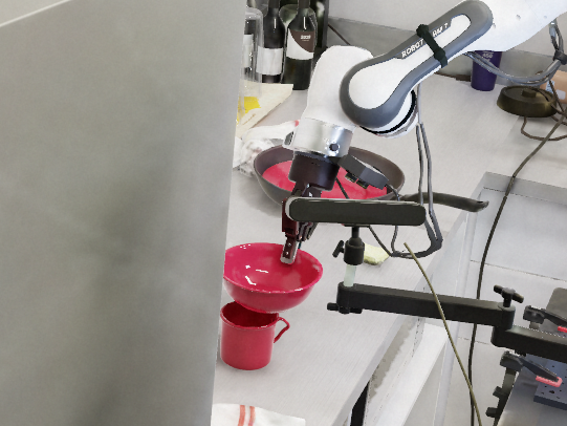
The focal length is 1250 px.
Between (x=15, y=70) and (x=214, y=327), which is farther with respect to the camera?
(x=214, y=327)

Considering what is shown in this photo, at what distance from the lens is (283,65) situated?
3297 mm

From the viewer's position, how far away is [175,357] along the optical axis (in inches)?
48.17

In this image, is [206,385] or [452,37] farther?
[452,37]

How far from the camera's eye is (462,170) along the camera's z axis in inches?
109.87

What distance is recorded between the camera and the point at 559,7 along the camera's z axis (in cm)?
189.2

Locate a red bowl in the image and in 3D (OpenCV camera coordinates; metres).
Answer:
(282,289), at (-0.002, 0.120, 1.975)

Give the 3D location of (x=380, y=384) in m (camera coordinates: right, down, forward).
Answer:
(0.193, 0.339, 2.479)

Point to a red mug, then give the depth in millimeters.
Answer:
(242,343), 1915 millimeters

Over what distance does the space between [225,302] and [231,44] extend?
100.5 centimetres

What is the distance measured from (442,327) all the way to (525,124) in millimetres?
553

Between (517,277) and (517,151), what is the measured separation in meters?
0.294

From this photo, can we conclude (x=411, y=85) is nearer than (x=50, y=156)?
No

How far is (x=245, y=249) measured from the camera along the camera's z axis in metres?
1.981

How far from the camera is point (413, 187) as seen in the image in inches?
105.37

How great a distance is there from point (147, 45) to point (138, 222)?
0.156 m

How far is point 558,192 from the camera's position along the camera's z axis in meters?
2.757

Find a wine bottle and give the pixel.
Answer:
(302, 38)

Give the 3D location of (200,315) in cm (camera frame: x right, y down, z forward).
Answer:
(-8.4, 10.3, 126.9)

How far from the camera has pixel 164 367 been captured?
1.198 meters
